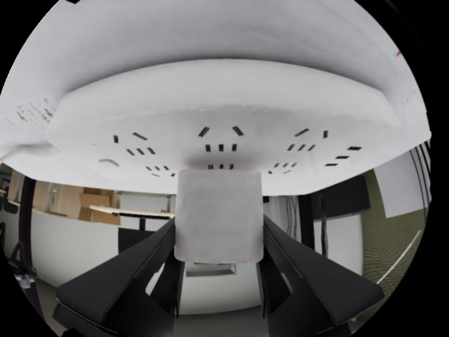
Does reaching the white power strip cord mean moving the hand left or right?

left

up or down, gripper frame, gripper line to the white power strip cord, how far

48 millimeters up

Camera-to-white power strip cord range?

approx. 92 millimeters

